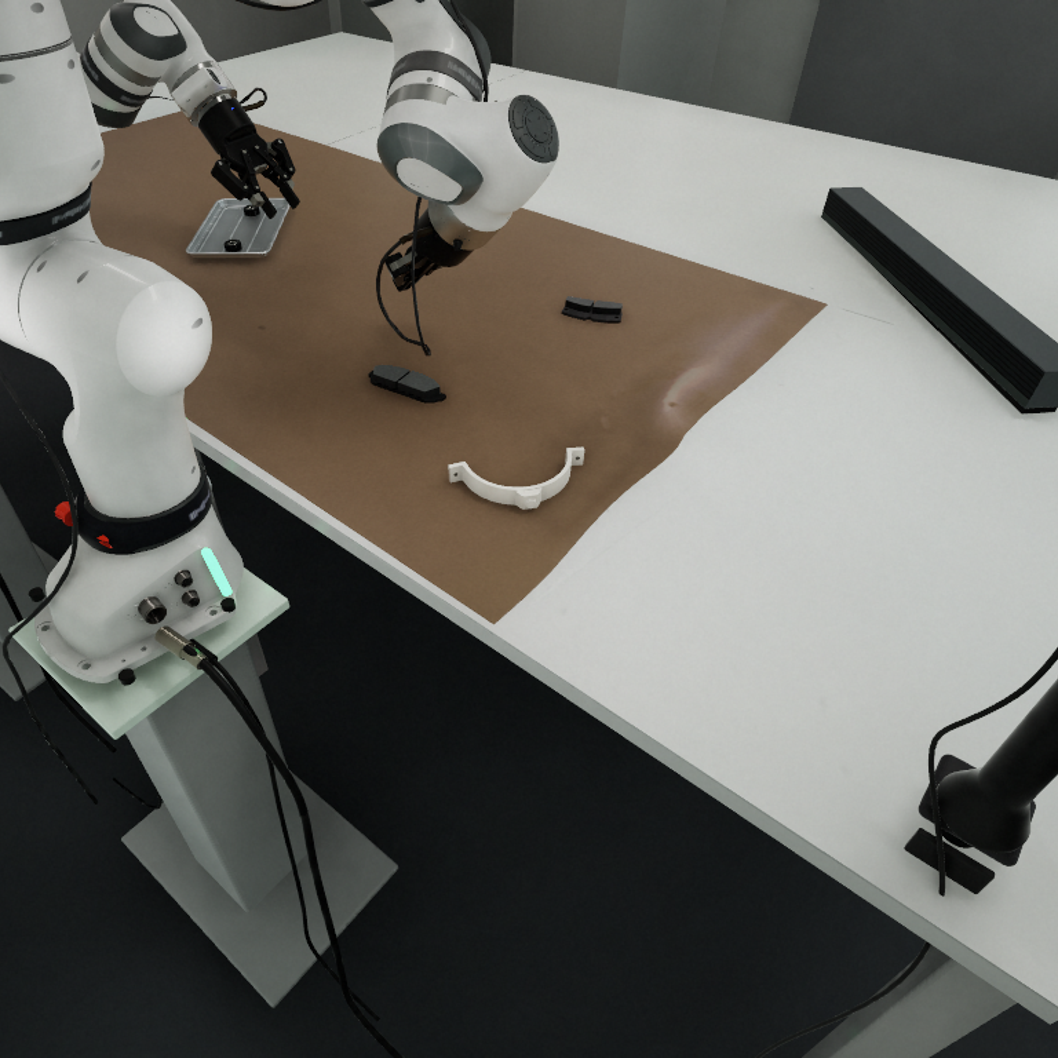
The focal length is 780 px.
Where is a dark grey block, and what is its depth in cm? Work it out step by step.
Location: (408, 380)
Edges: (371, 371), (446, 395)
Size in the image = sqrt((446 - 371)^2 + (395 - 371)^2) = 79 px
Actual size: about 10.7 cm
Depth = focal length * actual size / size in the image = 780 * 10.7 / 79 = 105.6 cm
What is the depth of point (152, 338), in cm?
59.4
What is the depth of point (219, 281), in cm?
126.0
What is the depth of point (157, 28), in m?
1.101
